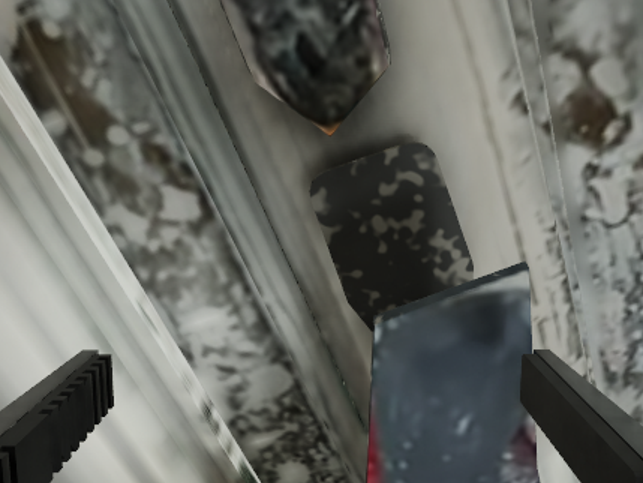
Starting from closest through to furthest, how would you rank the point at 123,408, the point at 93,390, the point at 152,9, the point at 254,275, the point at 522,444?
the point at 93,390 < the point at 522,444 < the point at 152,9 < the point at 254,275 < the point at 123,408

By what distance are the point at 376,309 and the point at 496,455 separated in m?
0.067

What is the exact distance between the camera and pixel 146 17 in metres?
0.202

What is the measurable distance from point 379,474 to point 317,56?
0.120 meters

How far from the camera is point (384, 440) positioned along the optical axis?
0.587 feet

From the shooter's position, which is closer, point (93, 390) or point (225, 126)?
point (93, 390)

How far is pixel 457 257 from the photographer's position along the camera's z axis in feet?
0.716

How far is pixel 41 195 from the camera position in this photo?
232 millimetres

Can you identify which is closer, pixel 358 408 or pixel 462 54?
pixel 462 54

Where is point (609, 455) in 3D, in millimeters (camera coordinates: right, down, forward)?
(44, 33, 98)

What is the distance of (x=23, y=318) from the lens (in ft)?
0.795

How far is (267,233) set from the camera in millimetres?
239

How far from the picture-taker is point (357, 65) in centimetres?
17.1

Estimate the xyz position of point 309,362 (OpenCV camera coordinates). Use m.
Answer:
(-0.005, 0.050, 0.265)

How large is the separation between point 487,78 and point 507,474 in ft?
0.410

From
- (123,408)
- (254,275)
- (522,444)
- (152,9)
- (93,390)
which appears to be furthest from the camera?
(123,408)

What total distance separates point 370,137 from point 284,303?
0.261 feet

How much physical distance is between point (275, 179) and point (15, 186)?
9.3cm

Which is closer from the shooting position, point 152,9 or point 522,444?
point 522,444

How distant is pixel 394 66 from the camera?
7.82 inches

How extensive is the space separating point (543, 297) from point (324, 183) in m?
0.109

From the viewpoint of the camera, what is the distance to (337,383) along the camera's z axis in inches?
10.72

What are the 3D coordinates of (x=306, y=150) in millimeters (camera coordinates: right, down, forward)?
(-5, -30, 213)
